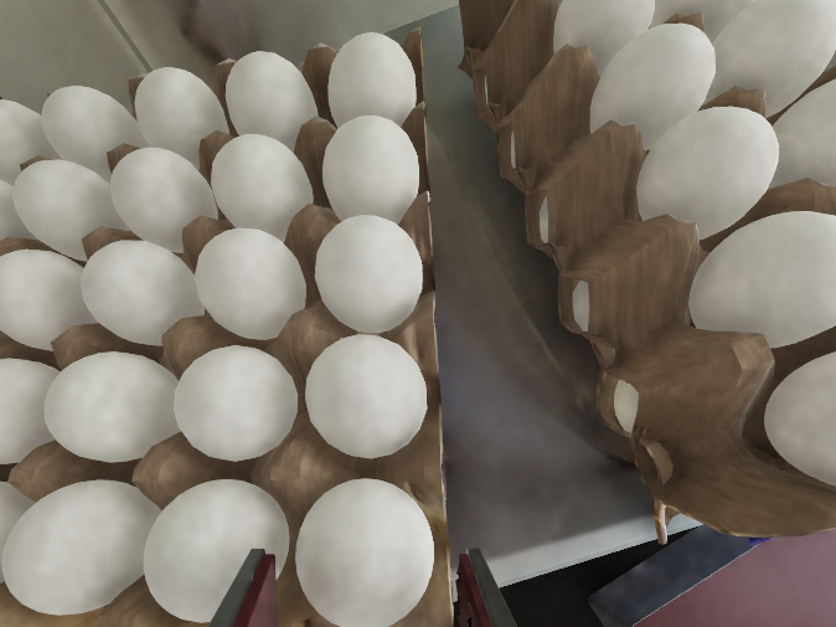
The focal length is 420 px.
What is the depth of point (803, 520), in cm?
11.5
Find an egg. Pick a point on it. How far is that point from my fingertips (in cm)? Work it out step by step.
Where the fingertips would meet: pixel (365, 588), depth ≈ 11.1 cm
Egg: pixel (369, 560), depth ≈ 10.9 cm
Ahead = object depth - fingertip depth = 10.9 - 11.1 = -0.2 cm
Right of the fingertips ≈ 0.1 cm
Down from the fingertips ≈ -0.9 cm
Distance = √(ahead² + right² + down²) = √((-0.2)² + 0.1² + (-0.9)²) = 0.9 cm
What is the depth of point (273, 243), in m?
0.160
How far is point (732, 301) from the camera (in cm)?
13.9
